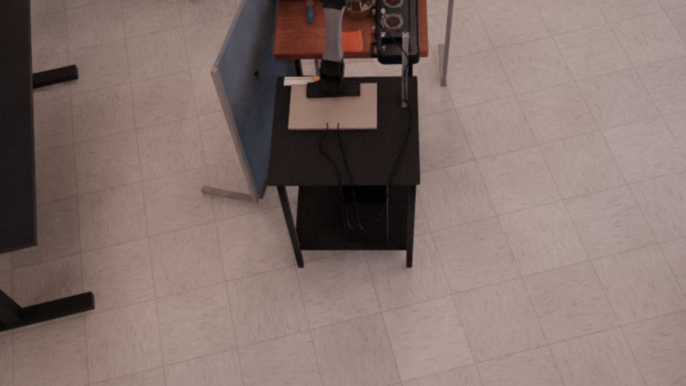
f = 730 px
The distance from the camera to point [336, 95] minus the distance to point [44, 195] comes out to -0.73 meters.
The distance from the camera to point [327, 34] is 2.55 meters.
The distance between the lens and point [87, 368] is 2.99 meters.
